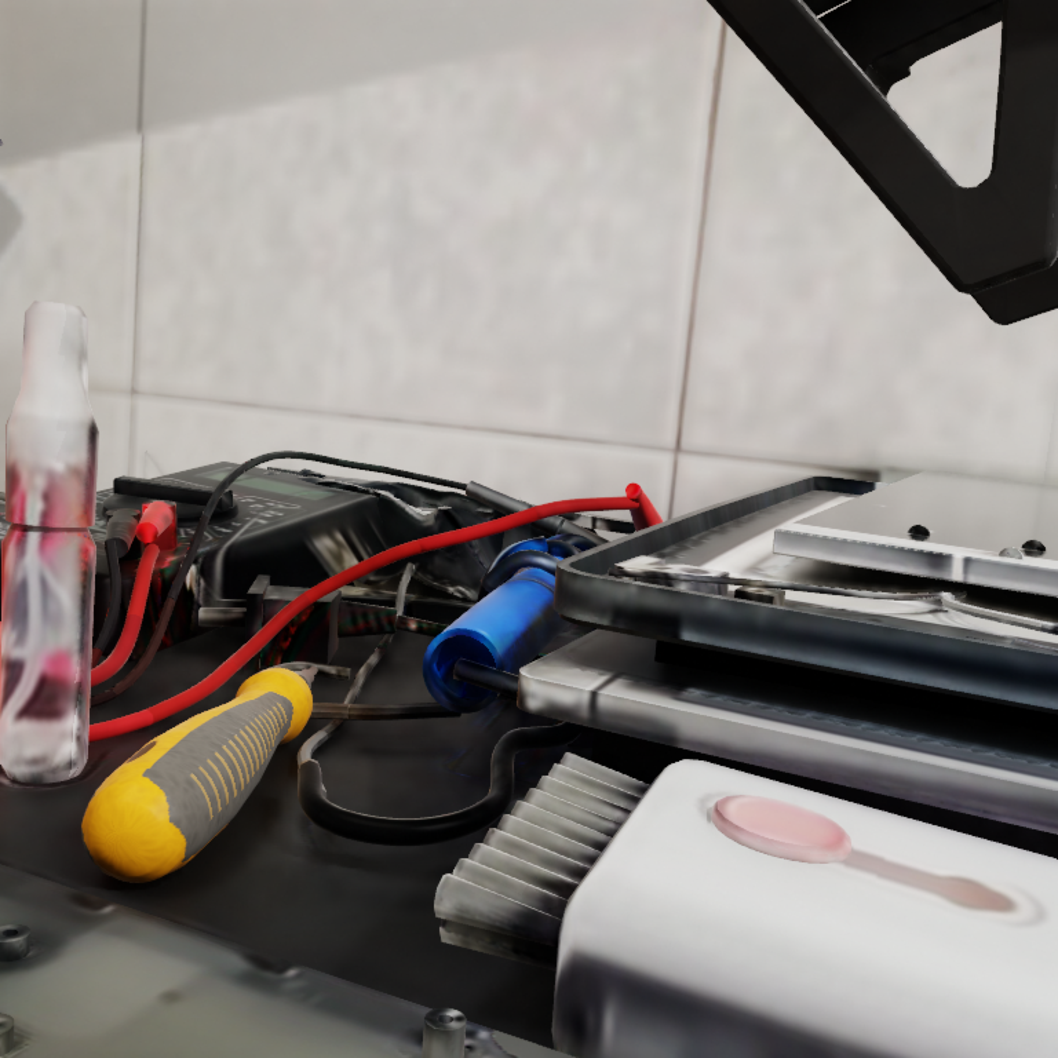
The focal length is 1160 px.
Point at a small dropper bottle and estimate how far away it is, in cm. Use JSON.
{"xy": [35, 575], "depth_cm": 19.9}
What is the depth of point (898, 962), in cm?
12.2
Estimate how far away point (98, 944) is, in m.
0.143
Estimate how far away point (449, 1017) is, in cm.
12.6
